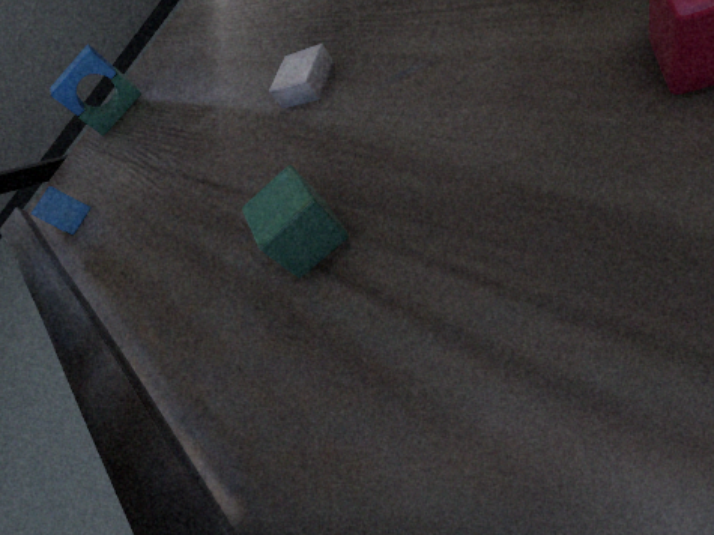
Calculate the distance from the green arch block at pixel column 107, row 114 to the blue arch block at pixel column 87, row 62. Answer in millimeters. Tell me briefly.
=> Somewhere around 52 mm.
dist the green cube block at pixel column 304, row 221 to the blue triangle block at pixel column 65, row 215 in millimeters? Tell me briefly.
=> Roughly 287 mm.
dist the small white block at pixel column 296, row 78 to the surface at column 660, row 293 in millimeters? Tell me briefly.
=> Somewhere around 195 mm.
